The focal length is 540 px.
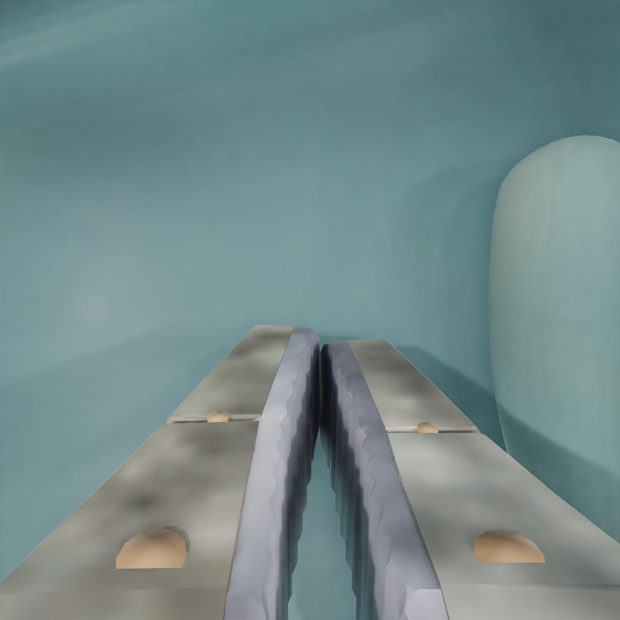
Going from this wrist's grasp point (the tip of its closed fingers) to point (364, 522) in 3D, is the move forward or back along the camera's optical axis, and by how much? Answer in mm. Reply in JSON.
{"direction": "back", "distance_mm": 52}

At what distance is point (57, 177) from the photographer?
14.6 cm

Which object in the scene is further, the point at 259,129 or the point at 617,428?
the point at 259,129

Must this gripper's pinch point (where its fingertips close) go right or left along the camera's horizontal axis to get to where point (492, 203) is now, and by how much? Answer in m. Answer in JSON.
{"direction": "right", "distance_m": 0.047}

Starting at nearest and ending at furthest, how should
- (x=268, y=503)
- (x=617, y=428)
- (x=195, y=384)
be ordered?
1. (x=268, y=503)
2. (x=617, y=428)
3. (x=195, y=384)

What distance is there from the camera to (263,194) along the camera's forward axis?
14.5 cm

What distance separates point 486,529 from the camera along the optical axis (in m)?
0.060

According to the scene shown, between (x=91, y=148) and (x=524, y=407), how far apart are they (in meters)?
0.128

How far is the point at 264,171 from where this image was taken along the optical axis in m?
0.146

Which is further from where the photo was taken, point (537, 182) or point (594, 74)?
point (594, 74)

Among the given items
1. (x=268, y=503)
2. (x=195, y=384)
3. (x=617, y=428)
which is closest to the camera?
(x=268, y=503)

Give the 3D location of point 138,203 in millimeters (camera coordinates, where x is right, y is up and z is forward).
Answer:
(-46, 29, 145)

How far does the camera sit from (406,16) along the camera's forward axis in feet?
0.485

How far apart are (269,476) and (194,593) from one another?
20 mm

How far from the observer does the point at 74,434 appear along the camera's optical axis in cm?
14.2

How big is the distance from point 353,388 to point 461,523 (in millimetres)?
36

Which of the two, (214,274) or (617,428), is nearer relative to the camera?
(617,428)

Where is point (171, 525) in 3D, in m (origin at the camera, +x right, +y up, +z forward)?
(-0.015, -0.023, 0.057)

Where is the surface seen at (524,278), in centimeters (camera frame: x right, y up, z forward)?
(4.7, 0.7, 11.8)

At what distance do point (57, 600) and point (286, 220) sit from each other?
111mm

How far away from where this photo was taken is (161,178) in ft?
0.478

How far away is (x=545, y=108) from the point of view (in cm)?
14.6

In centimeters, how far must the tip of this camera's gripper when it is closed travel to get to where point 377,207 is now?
4.8

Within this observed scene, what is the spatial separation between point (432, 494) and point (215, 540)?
0.091 ft

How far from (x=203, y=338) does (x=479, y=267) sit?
7.6 centimetres

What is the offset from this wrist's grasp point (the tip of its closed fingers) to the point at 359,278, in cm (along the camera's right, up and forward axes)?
(1.1, 2.4, 1.4)

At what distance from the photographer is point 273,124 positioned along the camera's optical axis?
0.480 ft
